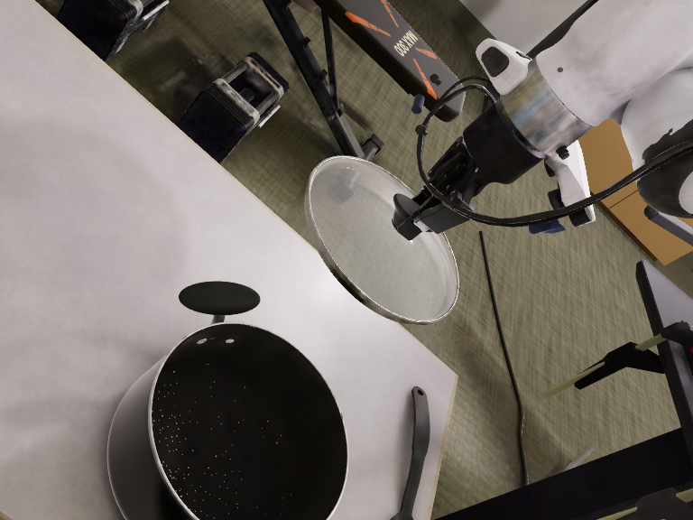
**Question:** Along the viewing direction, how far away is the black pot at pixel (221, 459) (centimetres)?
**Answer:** 69.8

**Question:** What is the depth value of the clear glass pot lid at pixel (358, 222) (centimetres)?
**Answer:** 70.3

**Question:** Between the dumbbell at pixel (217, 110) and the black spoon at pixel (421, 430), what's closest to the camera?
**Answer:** black spoon

